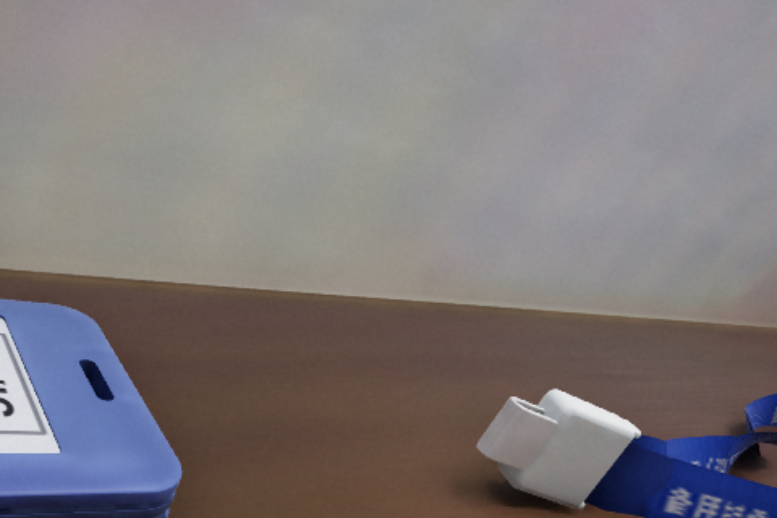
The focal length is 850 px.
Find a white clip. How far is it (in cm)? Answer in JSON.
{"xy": [559, 442], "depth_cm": 20.2}
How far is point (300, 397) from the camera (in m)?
0.225
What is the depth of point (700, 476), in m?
0.227
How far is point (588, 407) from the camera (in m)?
0.206
